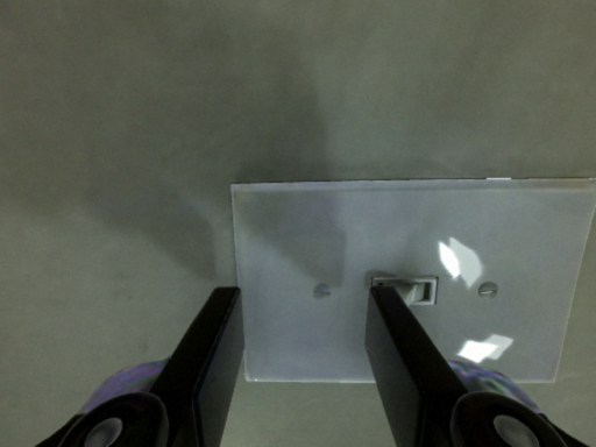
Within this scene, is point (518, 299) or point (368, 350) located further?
point (518, 299)

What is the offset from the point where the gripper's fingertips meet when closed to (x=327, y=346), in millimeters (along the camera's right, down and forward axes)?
(10, 20, 22)

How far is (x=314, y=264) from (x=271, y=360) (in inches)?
1.67

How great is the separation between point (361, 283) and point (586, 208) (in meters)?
0.078

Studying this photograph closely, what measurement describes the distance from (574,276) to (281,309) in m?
0.105

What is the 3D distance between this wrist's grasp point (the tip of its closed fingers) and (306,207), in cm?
3.4

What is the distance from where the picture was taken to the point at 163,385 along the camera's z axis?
43mm

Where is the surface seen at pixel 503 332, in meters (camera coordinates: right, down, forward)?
(0.077, 0.041, 0.100)

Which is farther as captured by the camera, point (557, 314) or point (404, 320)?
point (557, 314)

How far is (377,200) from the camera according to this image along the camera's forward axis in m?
0.089

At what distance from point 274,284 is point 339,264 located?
0.025 m

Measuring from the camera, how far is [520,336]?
100 mm

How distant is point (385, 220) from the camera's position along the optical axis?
9.1cm

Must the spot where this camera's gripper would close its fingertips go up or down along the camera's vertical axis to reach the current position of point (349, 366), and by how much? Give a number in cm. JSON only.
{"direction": "down", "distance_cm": 2.8}

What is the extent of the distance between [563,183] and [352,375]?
100mm

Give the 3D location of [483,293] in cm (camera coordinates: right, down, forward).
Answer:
(6.8, 2.6, 9.8)

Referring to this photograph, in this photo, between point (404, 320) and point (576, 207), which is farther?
point (576, 207)

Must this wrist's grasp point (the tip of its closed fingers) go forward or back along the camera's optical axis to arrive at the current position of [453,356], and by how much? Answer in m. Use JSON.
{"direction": "forward", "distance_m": 0.021}

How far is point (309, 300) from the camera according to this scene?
0.100 m

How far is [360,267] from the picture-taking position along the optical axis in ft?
0.317

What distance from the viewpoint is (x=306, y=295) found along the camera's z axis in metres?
0.099

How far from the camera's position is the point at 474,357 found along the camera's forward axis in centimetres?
10.2

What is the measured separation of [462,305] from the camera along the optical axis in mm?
99

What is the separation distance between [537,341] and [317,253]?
8.9 centimetres

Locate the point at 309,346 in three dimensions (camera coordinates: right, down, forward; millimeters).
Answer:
(4, 47, 103)
